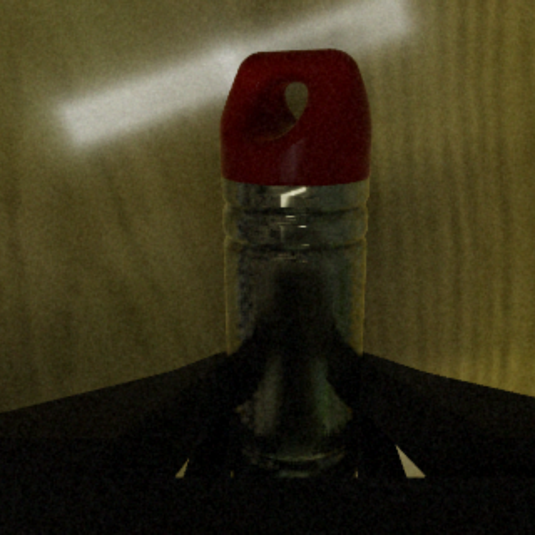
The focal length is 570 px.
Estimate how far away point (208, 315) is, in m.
0.180
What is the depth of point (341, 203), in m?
0.092
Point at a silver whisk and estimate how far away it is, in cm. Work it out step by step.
Pixel: (280, 415)
Opposite edges: (224, 262), (366, 262)
Size in the image = 366 - 224 = 142 px
Actual size ≈ 2.5 cm
Depth = focal length × actual size / size in the image = 570 × 2.5 / 142 = 10.0 cm
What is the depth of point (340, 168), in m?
0.090
